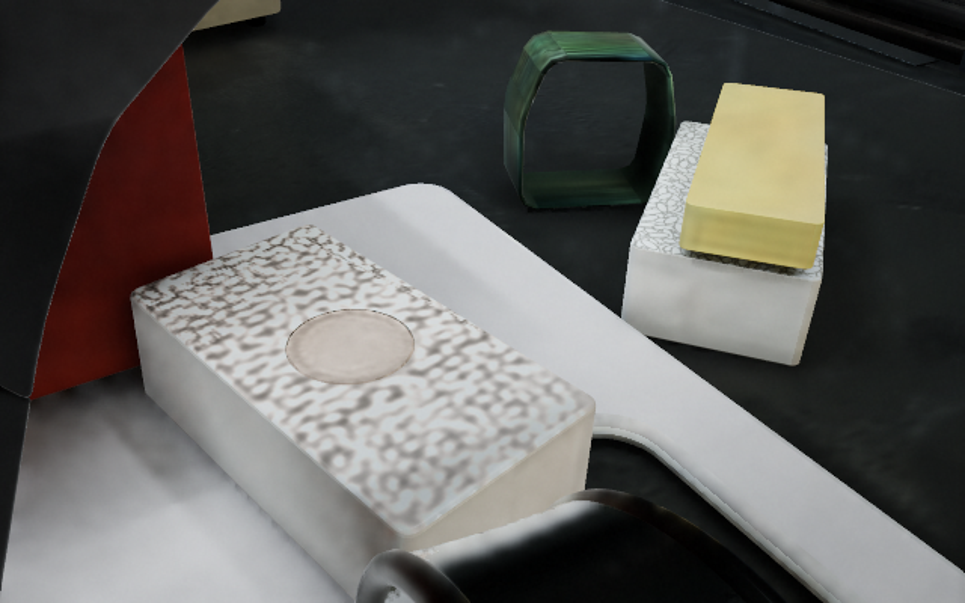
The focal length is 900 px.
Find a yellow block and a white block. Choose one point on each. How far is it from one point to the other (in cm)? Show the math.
Yellow block: pixel (750, 166), depth ≈ 18.4 cm
White block: pixel (324, 389), depth ≈ 12.8 cm
Gap in the image plane ≈ 8.7 cm
Depth gap = 18.4 - 12.8 = 5.6 cm
Straight-line distance = √(gap in the image plane² + depth gap²) = √(8.7² + 5.6²) = 10.3 cm
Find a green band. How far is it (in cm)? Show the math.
Position in the image: (631, 186)
Opposite edges: (589, 32), (589, 206)
Size in the image = 206 - 32 = 174 px
Real size ≈ 4.4 cm
Depth = focal length × real size / size in the image = 900 × 4.4 / 174 = 22.8 cm
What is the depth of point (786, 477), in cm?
14.8
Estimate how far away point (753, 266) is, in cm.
17.4
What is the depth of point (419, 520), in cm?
10.8
